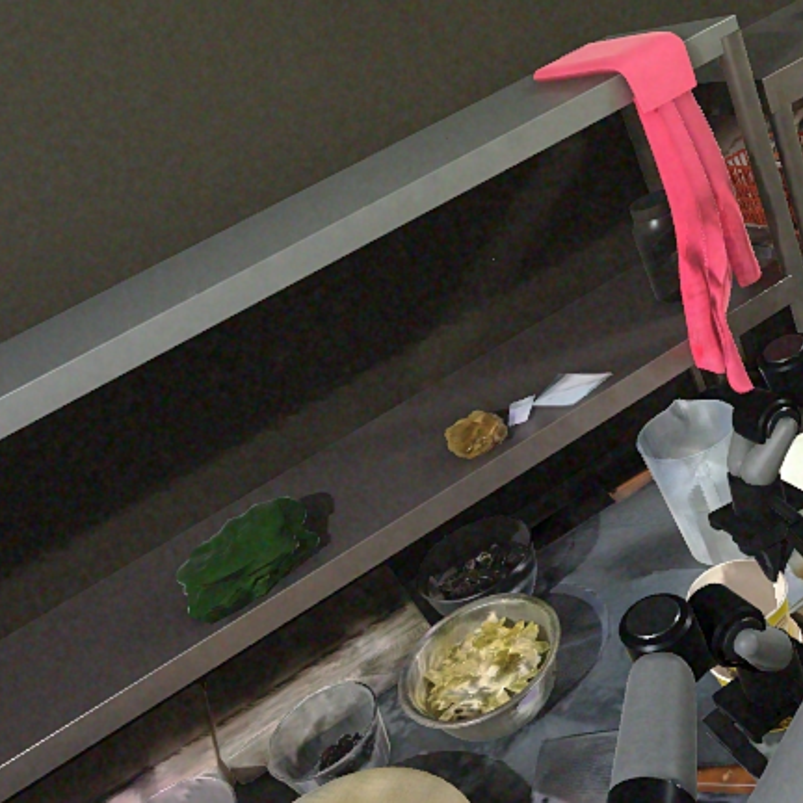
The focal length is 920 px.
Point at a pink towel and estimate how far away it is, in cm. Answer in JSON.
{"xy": [701, 216], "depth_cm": 121.2}
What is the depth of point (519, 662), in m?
1.242
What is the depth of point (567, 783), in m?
1.121
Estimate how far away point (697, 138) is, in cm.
120.8
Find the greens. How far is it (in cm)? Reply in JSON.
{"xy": [216, 573], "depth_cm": 116.3}
